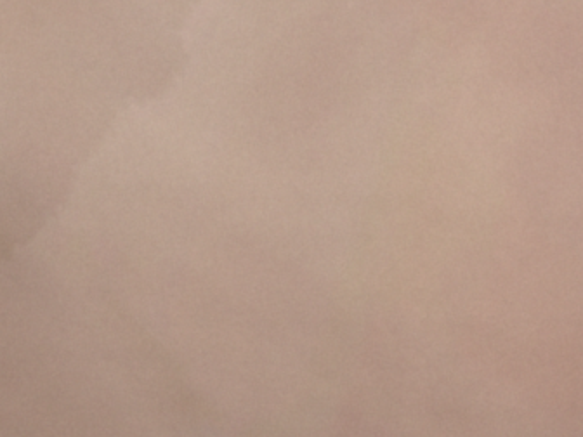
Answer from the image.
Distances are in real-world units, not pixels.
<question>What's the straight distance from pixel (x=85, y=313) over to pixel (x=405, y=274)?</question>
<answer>Straight line: 7.4 cm.</answer>
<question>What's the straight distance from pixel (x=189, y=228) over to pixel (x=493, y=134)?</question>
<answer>Straight line: 7.3 cm.</answer>
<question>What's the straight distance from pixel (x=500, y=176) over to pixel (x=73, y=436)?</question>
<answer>Straight line: 11.5 cm.</answer>
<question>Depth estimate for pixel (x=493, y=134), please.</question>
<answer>18.8 cm from the camera.</answer>
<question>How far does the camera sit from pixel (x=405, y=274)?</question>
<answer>Around 18.9 cm.</answer>
